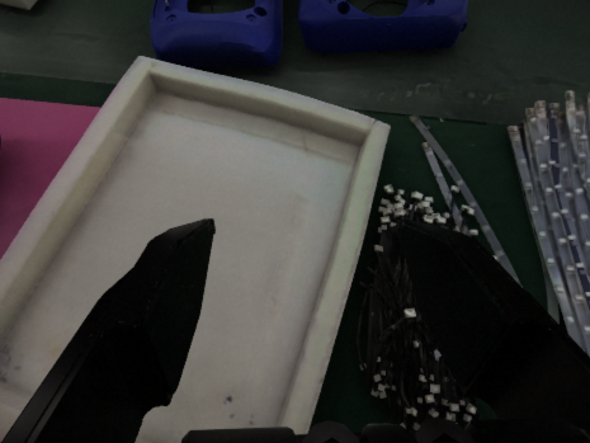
<question>Does the single led strip located at [462, 185] sit beyond the 20 cm mark from the camera? Write 1 for yes and 0 for no.</question>
<answer>1</answer>
<question>Does the blue housing located at [193, 42] sit beyond the 26 cm mark from the camera? Write 1 for yes and 0 for no.</question>
<answer>1</answer>
<question>Does the point at [456, 194] sit beyond the 66 cm mark from the camera? Write 1 for yes and 0 for no.</question>
<answer>0</answer>
<question>Does the point at [495, 161] sit beyond the 20 cm mark from the camera? Write 1 for yes and 0 for no.</question>
<answer>1</answer>
<question>Does the point at [160, 216] sit beyond the 40 cm mark from the camera? Write 1 for yes and 0 for no.</question>
<answer>0</answer>
<question>Does the point at [316, 24] sit beyond the 15 cm mark from the camera? Write 1 for yes and 0 for no.</question>
<answer>1</answer>
<question>Find the depth of the point at [505, 204]. Report lengths in centimetres.</question>
<answer>Estimated at 31.7 cm.</answer>
